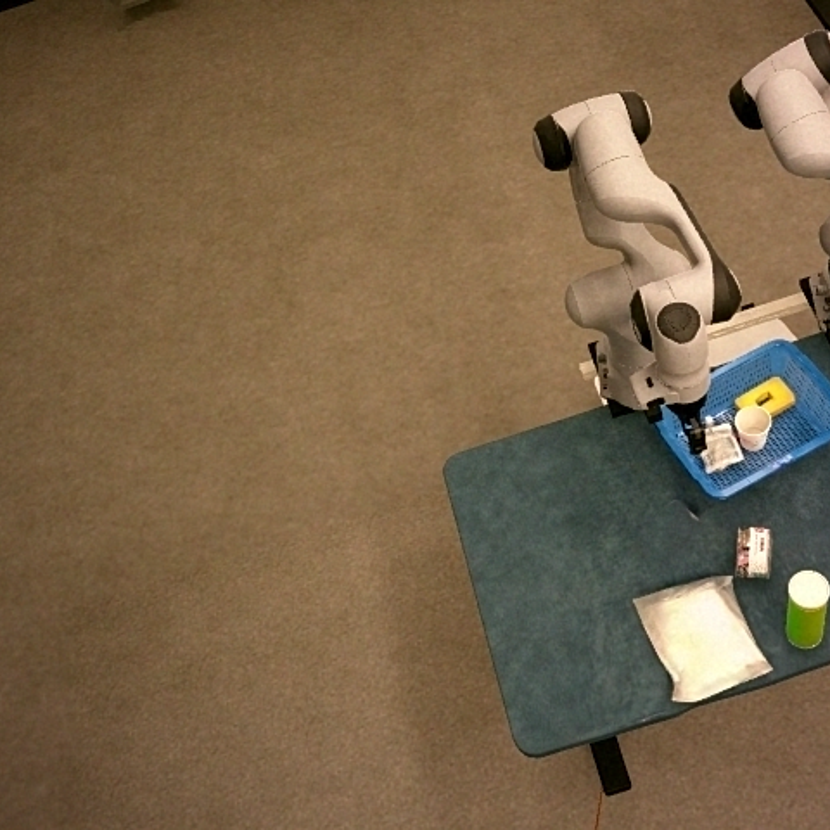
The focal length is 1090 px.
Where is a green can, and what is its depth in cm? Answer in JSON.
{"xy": [801, 637], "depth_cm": 200.8}
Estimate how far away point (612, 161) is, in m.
1.834
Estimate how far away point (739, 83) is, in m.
2.010
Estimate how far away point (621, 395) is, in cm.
238.0
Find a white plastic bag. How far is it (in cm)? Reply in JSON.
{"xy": [704, 623], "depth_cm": 207.2}
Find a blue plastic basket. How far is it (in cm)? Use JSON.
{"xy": [680, 450], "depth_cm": 221.5}
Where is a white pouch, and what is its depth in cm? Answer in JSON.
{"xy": [720, 452], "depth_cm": 227.3}
